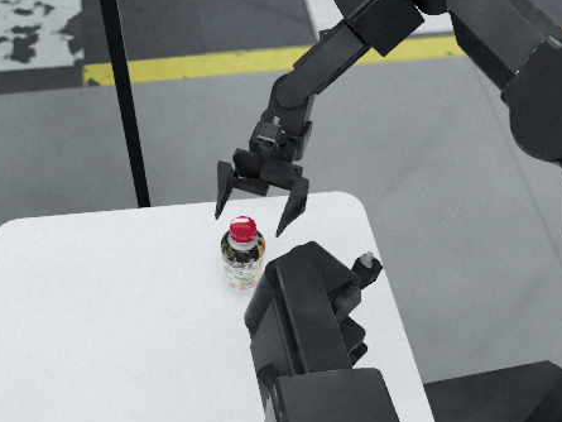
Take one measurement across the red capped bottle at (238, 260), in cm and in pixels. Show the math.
Actual span ≈ 6.5 cm
Opposite edges: (221, 260), (265, 260)
Span in the image = 265 - 221 = 44 px
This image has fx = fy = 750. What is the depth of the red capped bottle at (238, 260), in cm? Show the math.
Distance from the camera = focal length * actual span / span in the image = 750 * 6.5 / 44 = 110.8 cm
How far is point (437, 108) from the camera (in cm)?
246.9
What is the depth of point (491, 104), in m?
2.497
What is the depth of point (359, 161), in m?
2.316
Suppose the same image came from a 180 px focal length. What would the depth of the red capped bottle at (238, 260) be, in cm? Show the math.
Distance from the camera = focal length * actual span / span in the image = 180 * 6.5 / 44 = 26.6 cm
